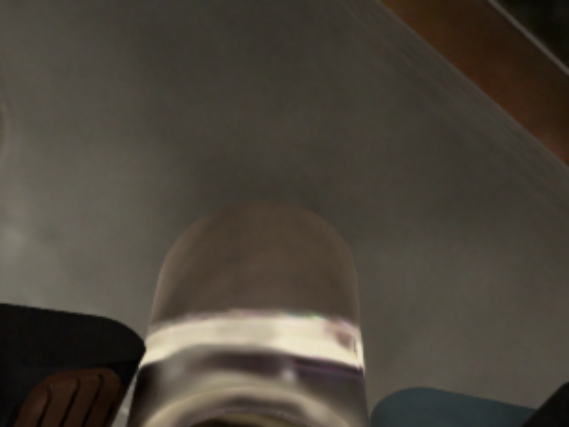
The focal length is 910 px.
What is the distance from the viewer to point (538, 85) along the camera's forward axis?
80.8cm

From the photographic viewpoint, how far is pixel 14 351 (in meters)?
0.118

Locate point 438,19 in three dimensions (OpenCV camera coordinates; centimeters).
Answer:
(12.9, -16.2, 77.9)

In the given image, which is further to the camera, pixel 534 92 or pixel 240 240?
pixel 534 92

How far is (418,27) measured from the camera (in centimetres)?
78.2

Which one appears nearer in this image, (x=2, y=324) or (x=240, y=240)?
(x=2, y=324)

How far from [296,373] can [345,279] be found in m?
0.031

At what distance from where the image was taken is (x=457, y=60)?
797mm

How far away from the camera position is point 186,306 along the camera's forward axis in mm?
134

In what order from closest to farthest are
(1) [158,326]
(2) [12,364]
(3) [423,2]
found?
(2) [12,364]
(1) [158,326]
(3) [423,2]

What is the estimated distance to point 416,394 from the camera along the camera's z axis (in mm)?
134

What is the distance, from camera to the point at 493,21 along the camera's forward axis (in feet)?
2.555

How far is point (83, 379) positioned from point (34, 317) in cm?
1.3

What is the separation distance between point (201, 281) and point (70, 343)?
22 millimetres

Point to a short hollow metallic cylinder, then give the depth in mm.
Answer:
[264, 298], 130 mm

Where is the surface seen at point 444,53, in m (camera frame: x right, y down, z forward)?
(0.137, -0.137, 0.794)

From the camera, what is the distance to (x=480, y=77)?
2.641 feet
